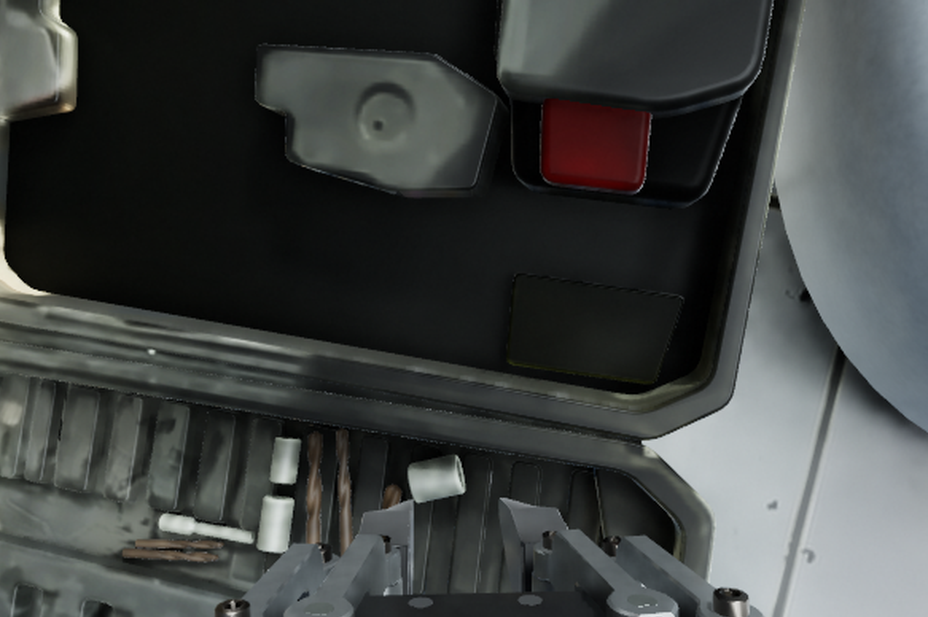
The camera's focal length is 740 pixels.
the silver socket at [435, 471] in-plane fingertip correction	6 mm left, 5 mm up
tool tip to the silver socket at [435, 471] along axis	26 mm
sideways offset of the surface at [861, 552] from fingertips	292 mm right
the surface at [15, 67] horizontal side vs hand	left
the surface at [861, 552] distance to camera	511 mm
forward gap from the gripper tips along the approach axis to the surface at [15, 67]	75 mm
